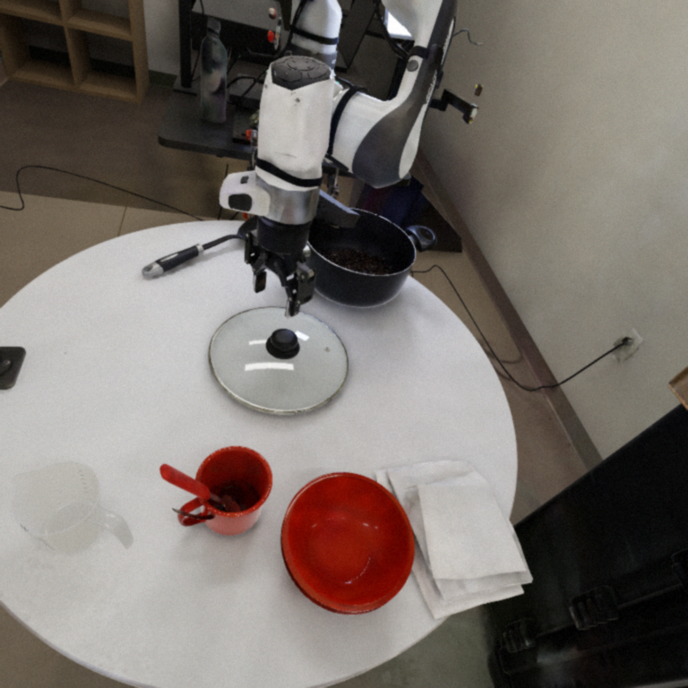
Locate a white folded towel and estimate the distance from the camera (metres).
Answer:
[480,548], 0.592 metres

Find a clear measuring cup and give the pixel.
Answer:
(49, 503)

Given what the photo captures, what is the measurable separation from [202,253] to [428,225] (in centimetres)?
178.2

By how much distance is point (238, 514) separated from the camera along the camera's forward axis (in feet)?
1.648

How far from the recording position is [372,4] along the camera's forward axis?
151.2 cm

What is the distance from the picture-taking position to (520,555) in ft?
1.960

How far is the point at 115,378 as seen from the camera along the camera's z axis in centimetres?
67.8

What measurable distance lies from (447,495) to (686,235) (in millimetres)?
1340

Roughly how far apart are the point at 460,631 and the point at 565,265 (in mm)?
1460

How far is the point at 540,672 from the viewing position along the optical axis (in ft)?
3.309

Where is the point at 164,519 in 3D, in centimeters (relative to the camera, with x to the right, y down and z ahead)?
(-23.0, 22.4, 55.7)

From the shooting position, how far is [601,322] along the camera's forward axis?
1682mm

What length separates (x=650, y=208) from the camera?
1.510 metres

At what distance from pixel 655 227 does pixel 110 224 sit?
7.379 feet

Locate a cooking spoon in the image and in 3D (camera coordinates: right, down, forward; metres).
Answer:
(185, 256), at (-0.318, -0.176, 0.877)

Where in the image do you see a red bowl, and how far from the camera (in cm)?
(325, 541), 56.6 cm

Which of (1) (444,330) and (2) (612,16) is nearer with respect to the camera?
(1) (444,330)

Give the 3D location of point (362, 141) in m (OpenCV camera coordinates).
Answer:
(0.023, -0.253, 0.543)

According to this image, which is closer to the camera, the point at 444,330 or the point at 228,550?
the point at 228,550

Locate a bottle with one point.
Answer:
(215, 93)

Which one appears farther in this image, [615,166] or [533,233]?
[533,233]

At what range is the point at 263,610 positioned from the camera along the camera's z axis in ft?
1.688

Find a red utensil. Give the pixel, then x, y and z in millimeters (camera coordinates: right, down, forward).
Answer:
(174,475), at (-175, 135, 449)
